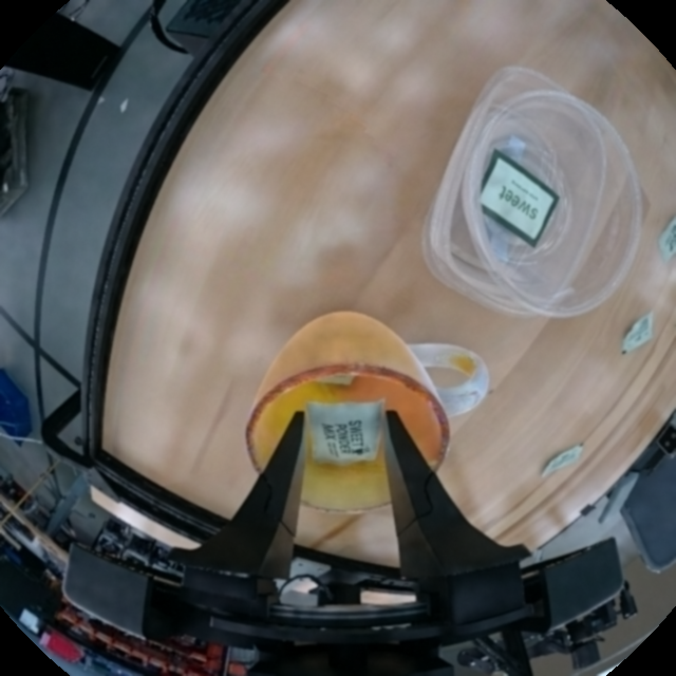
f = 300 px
**dist the point at (41, 194) to the round clear plastic tub at pixel (577, 244)? Tell me briefly.**
Straight line: 1.888 m.

**dist the white sweetener packet at pixel (351, 428) to the point at (564, 464)? Tell me briefly.**
Straight line: 0.338 m.

**dist the point at (326, 133) to the point at (622, 380)? Tell me briefly.**
Straight line: 0.385 m.

**dist the point at (120, 153) to the point at (307, 268)? Tell me briefly.**
Straight line: 1.270 m.

**Work out how far the round clear plastic tub at pixel (577, 244) is from the camera's viewpoint. Answer in a sentence.**
That's 0.132 m.

**what depth is the white sweetener packet at pixel (351, 428) at
Tell me briefly.**
Around 0.122 m.

**From the camera, how far is the point at (120, 153)? Tell me briefly.**
Close to 0.809 m.

